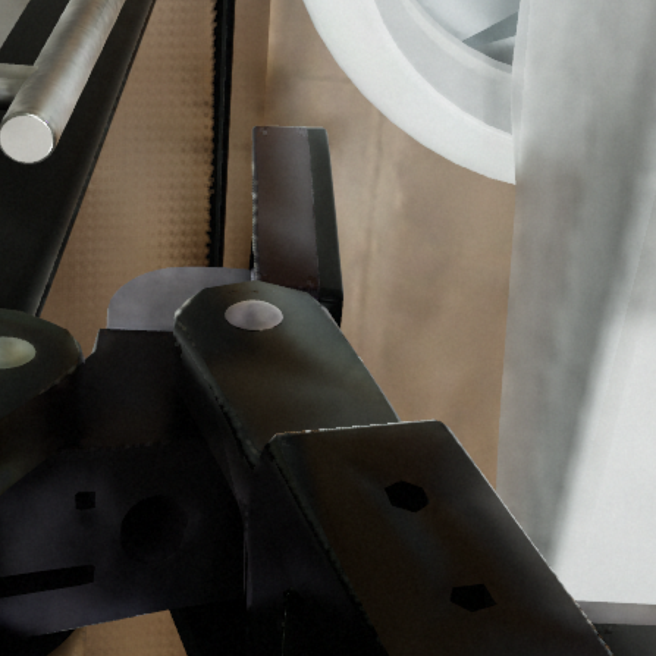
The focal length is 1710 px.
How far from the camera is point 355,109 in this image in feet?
3.479

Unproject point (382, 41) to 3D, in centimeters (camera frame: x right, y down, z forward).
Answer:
(1.4, -7.2, 43.0)

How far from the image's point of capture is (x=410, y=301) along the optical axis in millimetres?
1127

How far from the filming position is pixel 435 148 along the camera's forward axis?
17.76 inches

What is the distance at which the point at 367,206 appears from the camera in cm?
109.4

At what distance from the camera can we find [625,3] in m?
0.180

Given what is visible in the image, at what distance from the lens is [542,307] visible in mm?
224

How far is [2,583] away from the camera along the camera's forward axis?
0.123 meters

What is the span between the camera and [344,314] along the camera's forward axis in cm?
113.5

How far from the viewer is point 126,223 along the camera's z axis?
493 millimetres

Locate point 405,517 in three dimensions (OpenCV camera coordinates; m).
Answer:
(0.004, 0.011, 0.097)

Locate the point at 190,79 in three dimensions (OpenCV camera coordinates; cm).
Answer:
(-5.4, -9.7, 66.2)
